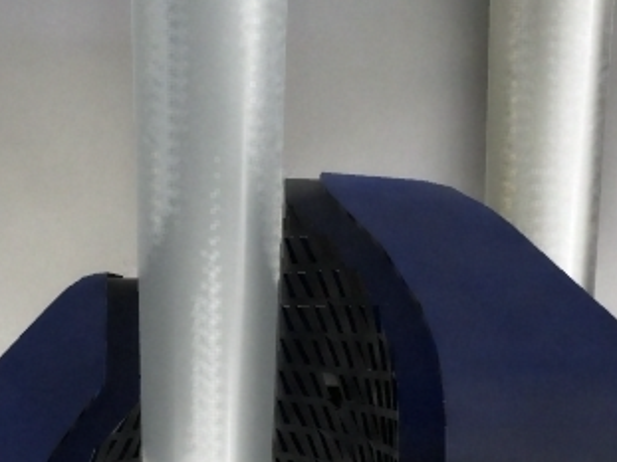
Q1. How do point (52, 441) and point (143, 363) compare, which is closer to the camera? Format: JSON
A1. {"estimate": "point (52, 441)"}

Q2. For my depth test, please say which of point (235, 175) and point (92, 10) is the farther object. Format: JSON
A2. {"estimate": "point (92, 10)"}

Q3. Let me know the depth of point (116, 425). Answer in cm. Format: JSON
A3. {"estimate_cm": 10.8}

